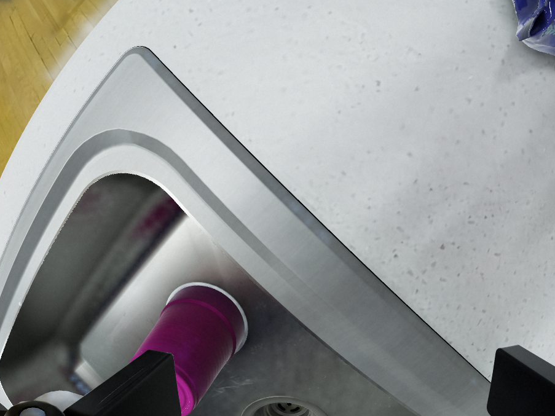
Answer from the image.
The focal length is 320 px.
far object pixel x=157, y=357 vs pixel x=394, y=306 - pixel x=394, y=306
estimated depth of pixel x=107, y=134 - 0.18 m
depth to pixel x=267, y=16 - 0.16 m
spatial distance pixel x=107, y=134 to pixel x=267, y=16 - 0.12 m
range to pixel x=457, y=400 - 0.16 m
lens-to-pixel x=504, y=91 distance - 0.14 m
